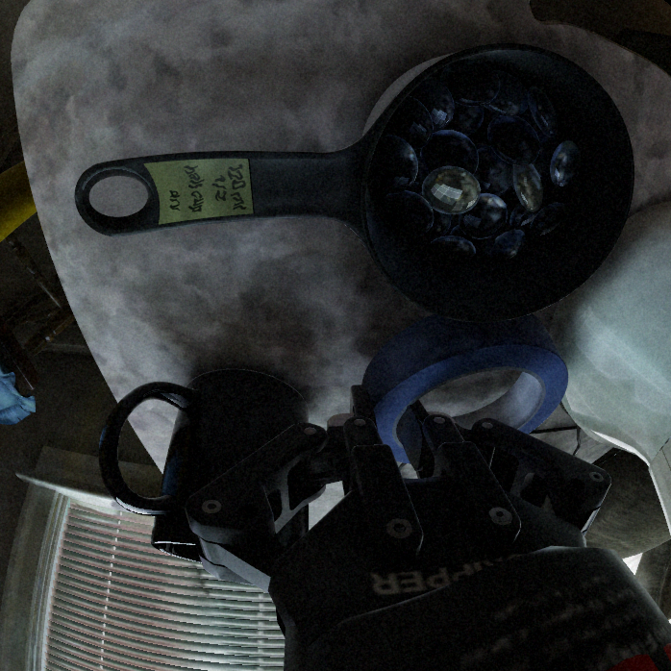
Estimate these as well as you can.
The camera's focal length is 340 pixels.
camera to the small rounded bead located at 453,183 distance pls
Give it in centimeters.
8.6
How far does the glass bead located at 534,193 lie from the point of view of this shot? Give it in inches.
3.4
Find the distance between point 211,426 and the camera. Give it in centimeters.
15.0
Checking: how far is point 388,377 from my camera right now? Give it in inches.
5.5
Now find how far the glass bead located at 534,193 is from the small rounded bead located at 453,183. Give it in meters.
0.028
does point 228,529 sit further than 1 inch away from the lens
yes
